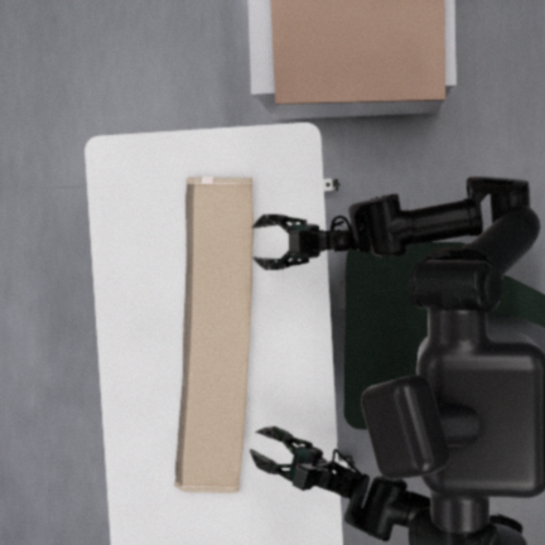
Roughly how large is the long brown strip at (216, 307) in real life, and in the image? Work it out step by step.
Physical span ≈ 79.7 cm
Edge pixels: (209, 493), (221, 178)
Span in the image = √((221 − 209)² + (493 − 178)²) = 315 px
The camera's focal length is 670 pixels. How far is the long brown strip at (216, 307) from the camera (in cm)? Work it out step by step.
Distance = focal length × physical span ÷ span in the image = 670 × 79.7 ÷ 315 = 169.5 cm
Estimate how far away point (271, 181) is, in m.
1.685
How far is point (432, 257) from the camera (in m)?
1.205
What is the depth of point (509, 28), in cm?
239.0
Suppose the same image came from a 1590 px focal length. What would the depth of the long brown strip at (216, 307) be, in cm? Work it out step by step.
Distance = focal length × physical span ÷ span in the image = 1590 × 79.7 ÷ 315 = 402.3 cm
